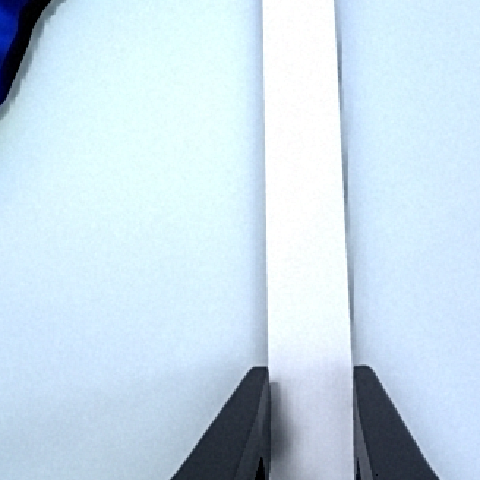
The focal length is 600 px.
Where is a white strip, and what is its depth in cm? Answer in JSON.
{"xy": [316, 455], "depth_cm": 10.7}
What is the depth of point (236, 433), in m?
0.08
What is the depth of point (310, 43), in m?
0.13
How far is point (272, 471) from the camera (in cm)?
10.7
